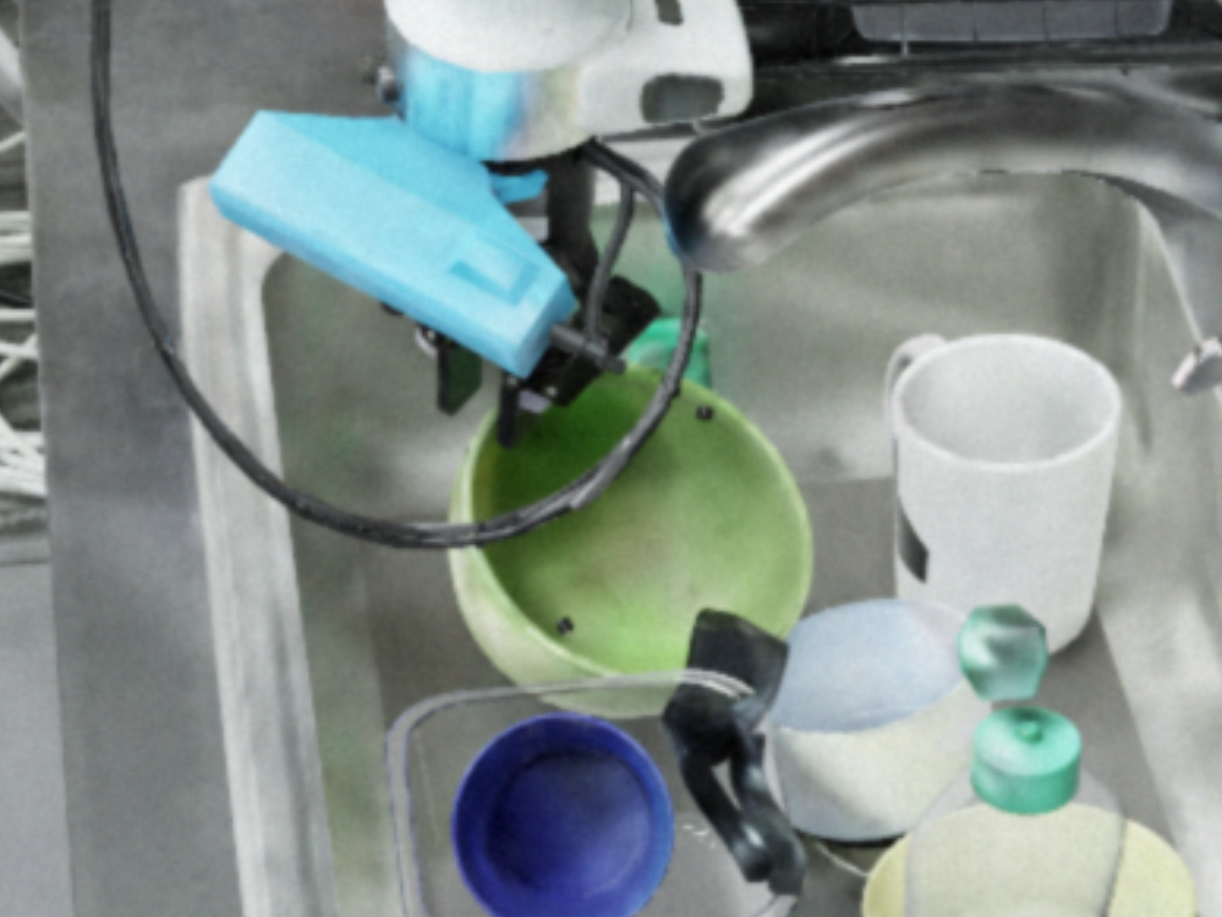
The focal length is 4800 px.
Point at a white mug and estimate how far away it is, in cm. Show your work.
Pixel: (968, 540)
Opposite edges: (894, 470), (1108, 504)
Apparent size = sqrt((1108 - 894)**2 + (504 - 470)**2) = 217 px
Actual size ~ 8.5 cm
Depth = focal length * actual size / apparent size = 4800 * 8.5 / 217 = 188.0 cm
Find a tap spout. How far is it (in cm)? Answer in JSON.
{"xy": [996, 127], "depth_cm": 163.7}
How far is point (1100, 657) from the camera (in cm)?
192.2
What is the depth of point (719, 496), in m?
1.928
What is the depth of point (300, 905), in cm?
163.7
